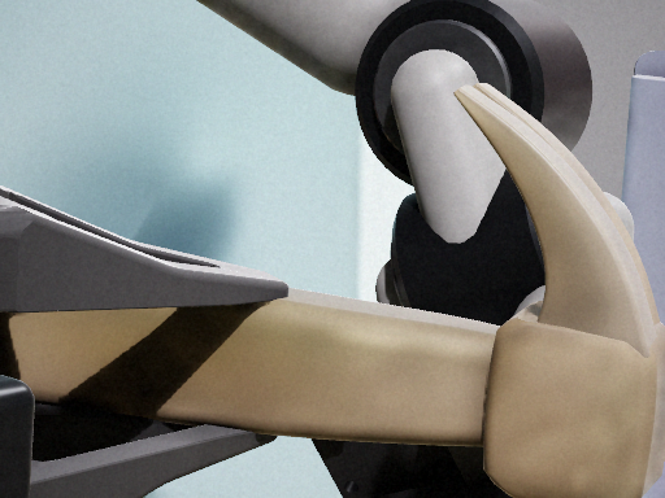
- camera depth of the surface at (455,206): 59.8 cm
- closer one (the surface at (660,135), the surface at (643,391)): the surface at (643,391)
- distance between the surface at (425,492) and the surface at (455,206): 10.9 cm
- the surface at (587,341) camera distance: 40.4 cm
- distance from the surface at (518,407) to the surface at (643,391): 2.6 cm
